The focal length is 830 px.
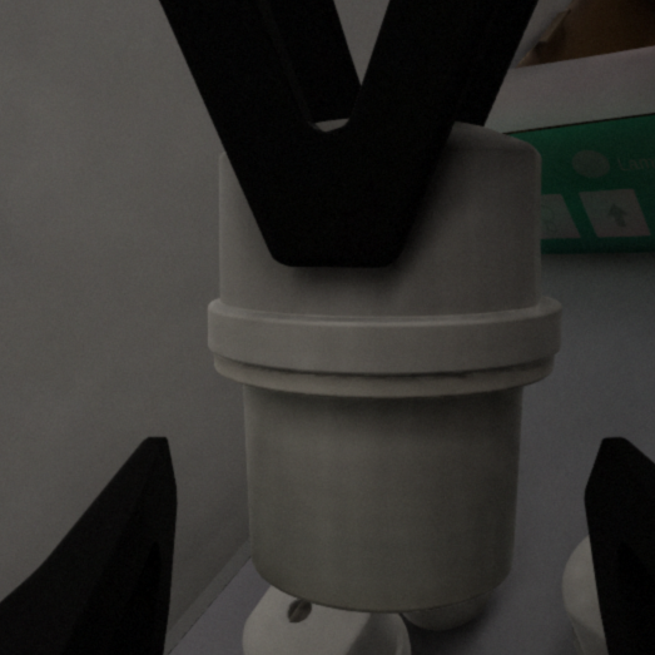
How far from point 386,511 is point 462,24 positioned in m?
0.057

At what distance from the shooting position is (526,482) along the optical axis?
13.46 inches

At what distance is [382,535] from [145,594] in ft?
0.111

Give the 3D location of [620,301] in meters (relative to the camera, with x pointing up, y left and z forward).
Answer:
(0.013, -0.143, 0.407)

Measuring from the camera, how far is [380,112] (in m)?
0.088

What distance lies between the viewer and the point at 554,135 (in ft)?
1.342

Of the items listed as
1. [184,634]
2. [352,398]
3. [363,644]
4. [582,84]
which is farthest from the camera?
[582,84]

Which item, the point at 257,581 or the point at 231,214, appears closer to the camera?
the point at 231,214

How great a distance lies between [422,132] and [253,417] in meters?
0.046

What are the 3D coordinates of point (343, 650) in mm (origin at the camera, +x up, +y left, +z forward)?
(-96, -5, 240)

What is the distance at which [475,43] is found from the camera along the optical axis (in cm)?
8.5

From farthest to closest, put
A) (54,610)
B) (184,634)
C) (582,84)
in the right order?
(582,84), (184,634), (54,610)

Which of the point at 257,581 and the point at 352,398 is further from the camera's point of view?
the point at 257,581

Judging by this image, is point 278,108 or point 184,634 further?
point 184,634

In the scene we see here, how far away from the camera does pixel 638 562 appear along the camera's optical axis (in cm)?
11.3

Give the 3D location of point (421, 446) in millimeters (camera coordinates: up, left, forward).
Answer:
(-15, -12, 103)

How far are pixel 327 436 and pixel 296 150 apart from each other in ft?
0.117

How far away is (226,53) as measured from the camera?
0.089 m

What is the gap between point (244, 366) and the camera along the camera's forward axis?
0.347ft

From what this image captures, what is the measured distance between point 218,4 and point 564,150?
0.351 metres

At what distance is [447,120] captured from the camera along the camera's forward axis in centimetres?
8.8

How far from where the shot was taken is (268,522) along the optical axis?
113 mm

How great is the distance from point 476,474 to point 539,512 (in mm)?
236
